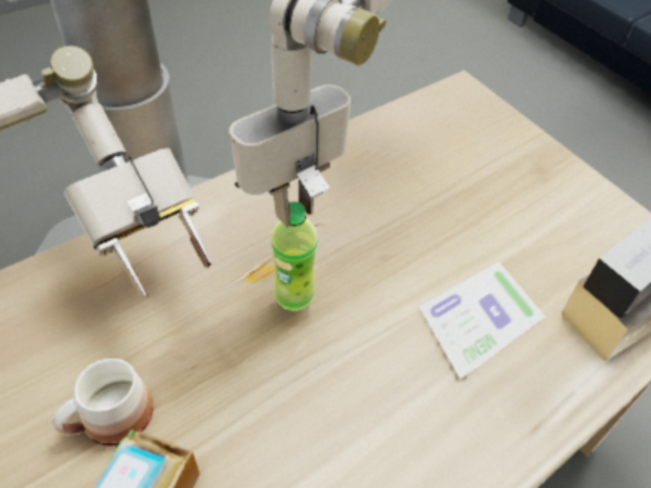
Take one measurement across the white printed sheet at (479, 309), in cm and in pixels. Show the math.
Physical size ≈ 13.4 cm
Opposite edges: (463, 281), (502, 347)
Apparent size = √((502 - 463)² + (347 - 281)²) = 77 px
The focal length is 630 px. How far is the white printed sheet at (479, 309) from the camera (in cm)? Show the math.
Depth = focal length × physical size / apparent size = 630 × 13.4 / 77 = 109.6 cm
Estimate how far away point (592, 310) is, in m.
0.991
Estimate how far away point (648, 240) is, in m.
0.962
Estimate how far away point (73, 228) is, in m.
1.567
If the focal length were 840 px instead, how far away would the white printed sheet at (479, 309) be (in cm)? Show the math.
Depth = focal length × physical size / apparent size = 840 × 13.4 / 77 = 146.2 cm
